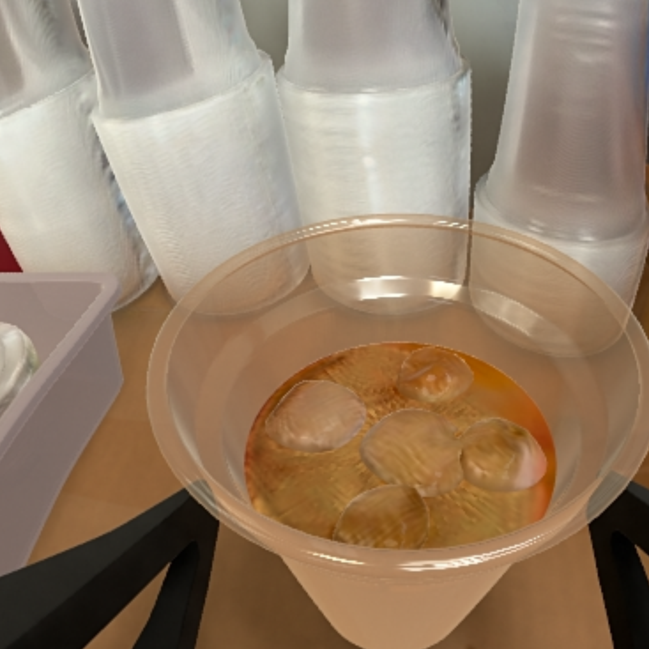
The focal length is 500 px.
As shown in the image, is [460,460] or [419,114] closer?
[460,460]

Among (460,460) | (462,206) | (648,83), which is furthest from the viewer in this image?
(462,206)

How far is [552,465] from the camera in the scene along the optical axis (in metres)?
0.093

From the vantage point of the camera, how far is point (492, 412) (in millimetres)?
107

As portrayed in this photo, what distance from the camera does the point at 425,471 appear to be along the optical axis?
0.093 m

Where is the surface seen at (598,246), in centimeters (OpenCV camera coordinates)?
(11.4, -3.2, 18.5)

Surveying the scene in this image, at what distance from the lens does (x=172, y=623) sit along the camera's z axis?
89 millimetres

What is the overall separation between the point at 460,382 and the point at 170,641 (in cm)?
8.6

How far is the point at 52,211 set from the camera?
0.230 meters

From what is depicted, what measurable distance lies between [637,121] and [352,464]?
0.572ft

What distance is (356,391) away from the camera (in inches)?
4.58

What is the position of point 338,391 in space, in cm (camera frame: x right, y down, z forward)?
(0.3, 1.5, 11.2)

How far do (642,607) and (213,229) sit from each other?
0.719ft

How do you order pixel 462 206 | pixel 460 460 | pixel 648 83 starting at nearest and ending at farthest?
pixel 460 460 → pixel 648 83 → pixel 462 206

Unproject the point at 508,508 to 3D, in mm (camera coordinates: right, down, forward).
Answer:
(35, 36, 87)

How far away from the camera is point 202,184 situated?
0.694 ft

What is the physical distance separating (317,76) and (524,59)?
0.084m

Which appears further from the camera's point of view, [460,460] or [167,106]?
[167,106]

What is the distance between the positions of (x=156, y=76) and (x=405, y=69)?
0.100 m

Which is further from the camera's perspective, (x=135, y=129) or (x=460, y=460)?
(x=135, y=129)

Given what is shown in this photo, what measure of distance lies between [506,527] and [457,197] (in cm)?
17.3

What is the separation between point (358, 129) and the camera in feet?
0.616

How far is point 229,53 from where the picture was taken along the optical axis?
0.618 feet
